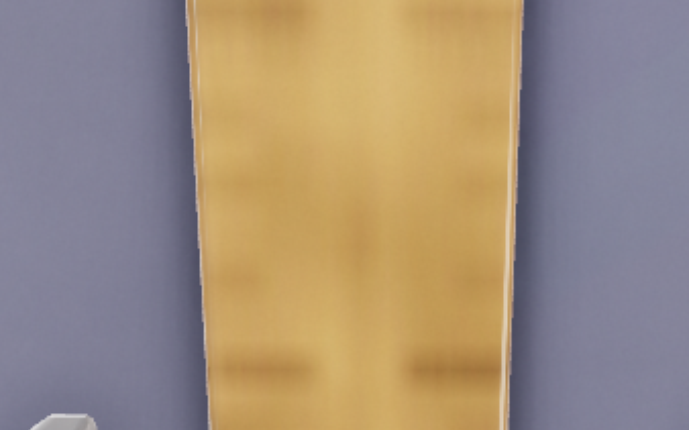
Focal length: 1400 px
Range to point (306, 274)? 10 cm
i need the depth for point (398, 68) 10 cm
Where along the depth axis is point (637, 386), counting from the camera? 11 cm
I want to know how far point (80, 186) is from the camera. 11 cm
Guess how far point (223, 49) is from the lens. 10 cm
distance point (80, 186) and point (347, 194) 2 cm
